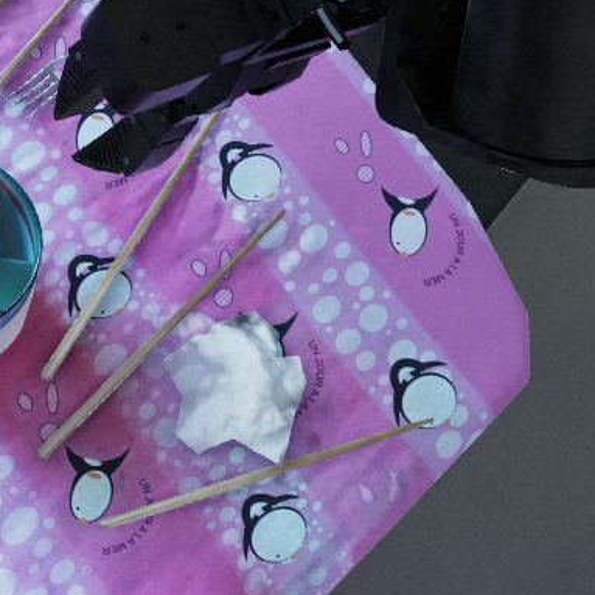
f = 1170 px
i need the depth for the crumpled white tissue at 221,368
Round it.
approximately 78cm
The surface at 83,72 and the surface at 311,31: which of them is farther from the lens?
the surface at 83,72
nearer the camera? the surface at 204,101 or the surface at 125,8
the surface at 125,8
